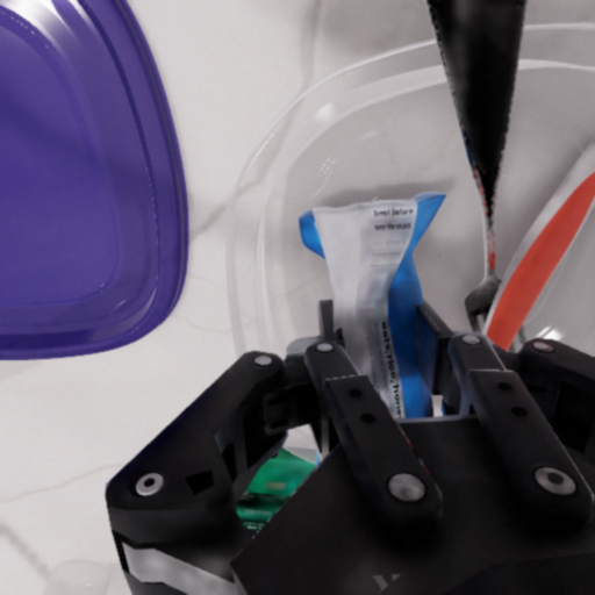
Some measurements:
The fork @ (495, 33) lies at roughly 9.0 cm from the camera.
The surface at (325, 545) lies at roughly 7.0 cm from the camera.
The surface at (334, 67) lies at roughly 14.5 cm from the camera.
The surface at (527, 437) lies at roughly 8.2 cm from the camera.
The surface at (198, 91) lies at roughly 14.7 cm from the camera.
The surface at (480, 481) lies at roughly 8.0 cm from the camera.
